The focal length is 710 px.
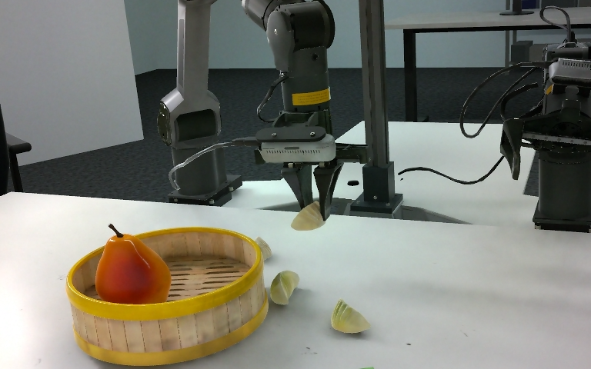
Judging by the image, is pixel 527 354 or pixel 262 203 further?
pixel 262 203

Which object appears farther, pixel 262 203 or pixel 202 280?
pixel 262 203

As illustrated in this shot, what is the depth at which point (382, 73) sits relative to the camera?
3.639 ft

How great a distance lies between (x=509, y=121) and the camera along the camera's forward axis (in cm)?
85.6

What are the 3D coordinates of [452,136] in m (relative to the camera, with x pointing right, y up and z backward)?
(0.350, 0.108, -1.577)

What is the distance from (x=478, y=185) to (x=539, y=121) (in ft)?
1.258

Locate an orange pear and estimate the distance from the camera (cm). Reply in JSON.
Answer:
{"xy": [138, 271], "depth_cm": 73.0}

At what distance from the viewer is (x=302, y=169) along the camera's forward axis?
856 mm

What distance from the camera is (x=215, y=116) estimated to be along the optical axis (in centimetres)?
118.7

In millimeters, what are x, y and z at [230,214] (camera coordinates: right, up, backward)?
(-104, -49, -1126)

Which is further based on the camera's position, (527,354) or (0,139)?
(0,139)

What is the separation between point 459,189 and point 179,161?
1.592 feet

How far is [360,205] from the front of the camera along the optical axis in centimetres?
115.7

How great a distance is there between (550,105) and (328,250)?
0.341 meters

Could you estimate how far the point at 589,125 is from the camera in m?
0.850

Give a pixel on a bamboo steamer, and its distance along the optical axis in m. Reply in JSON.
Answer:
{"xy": [225, 304], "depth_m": 0.722}

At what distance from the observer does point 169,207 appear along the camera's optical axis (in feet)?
3.876

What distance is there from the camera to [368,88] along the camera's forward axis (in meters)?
1.117

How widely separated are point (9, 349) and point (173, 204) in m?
0.465
